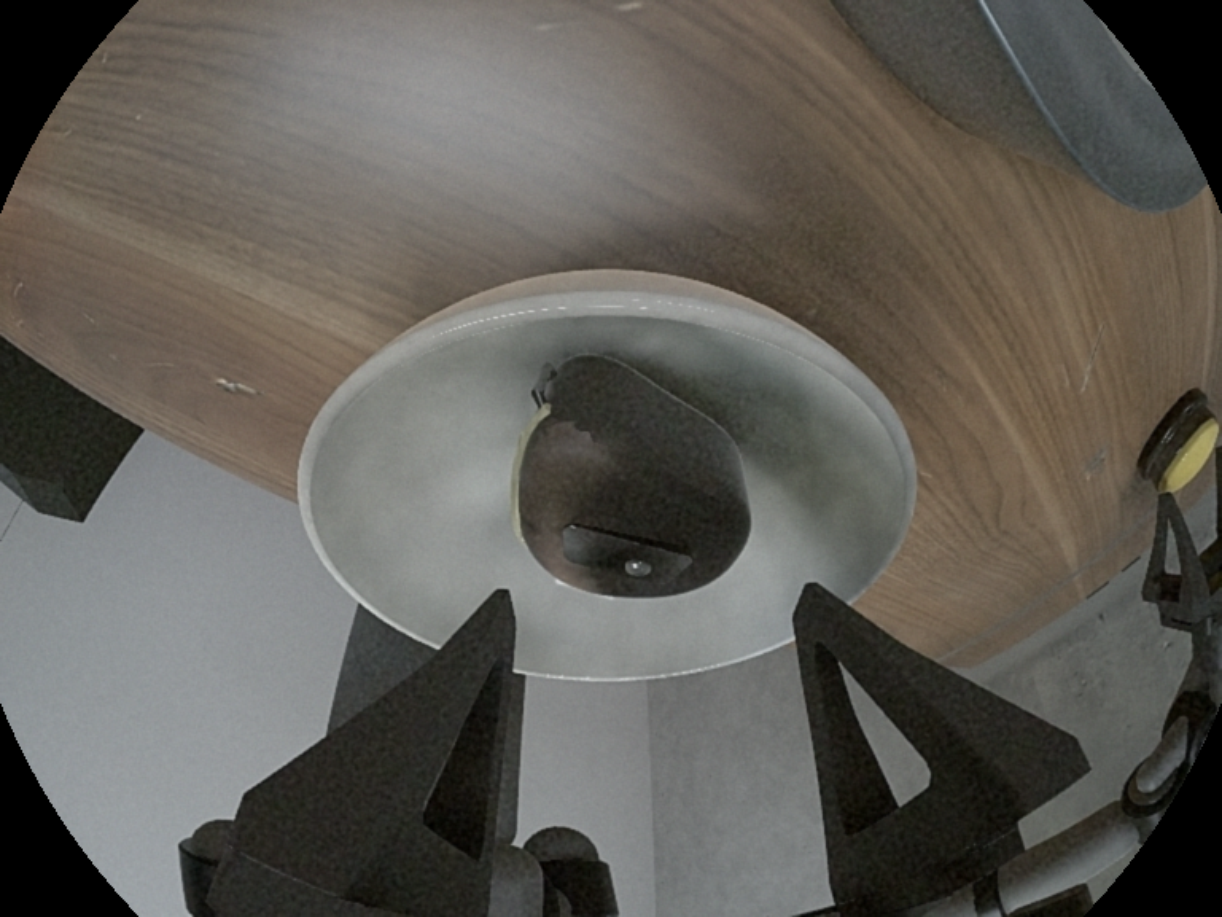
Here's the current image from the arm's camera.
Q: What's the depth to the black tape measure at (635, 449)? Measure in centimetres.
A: about 9.7 centimetres
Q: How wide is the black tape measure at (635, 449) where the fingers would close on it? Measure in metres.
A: about 0.060 metres
